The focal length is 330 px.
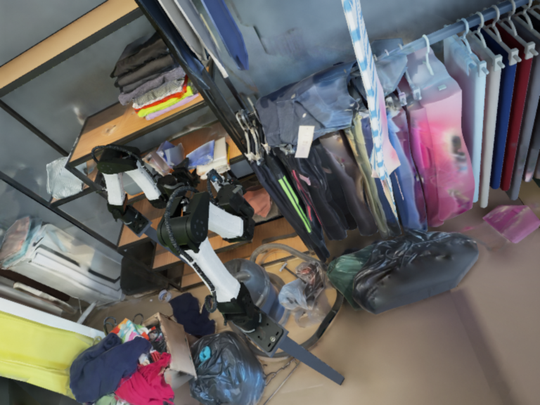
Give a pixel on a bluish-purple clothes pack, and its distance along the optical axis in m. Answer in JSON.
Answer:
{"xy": [197, 158], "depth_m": 1.425}

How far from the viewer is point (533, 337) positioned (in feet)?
4.632

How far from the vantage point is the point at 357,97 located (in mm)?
1189

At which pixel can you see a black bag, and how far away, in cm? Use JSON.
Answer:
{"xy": [422, 260], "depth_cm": 159.4}

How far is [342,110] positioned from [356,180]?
0.342m

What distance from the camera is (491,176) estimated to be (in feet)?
4.966

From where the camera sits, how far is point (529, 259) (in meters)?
1.580

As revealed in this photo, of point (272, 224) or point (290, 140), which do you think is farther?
point (272, 224)

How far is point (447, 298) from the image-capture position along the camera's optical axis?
163.3 centimetres

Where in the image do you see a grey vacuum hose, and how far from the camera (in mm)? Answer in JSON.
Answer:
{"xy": [259, 249], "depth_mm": 2035}

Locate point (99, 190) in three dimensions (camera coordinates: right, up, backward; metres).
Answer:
(-0.661, 0.045, -1.297)

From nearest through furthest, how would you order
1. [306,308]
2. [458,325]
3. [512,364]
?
[512,364]
[458,325]
[306,308]

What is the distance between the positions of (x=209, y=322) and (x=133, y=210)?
97.8cm

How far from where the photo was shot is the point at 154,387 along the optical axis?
1.418 m

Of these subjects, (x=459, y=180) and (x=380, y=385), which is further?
(x=380, y=385)

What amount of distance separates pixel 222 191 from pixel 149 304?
1825 millimetres

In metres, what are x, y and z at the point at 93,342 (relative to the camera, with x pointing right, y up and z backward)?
(-0.876, -0.695, -1.657)

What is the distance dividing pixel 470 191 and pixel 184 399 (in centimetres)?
172.9

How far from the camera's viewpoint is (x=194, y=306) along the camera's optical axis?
221.8cm

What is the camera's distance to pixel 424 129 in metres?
1.184
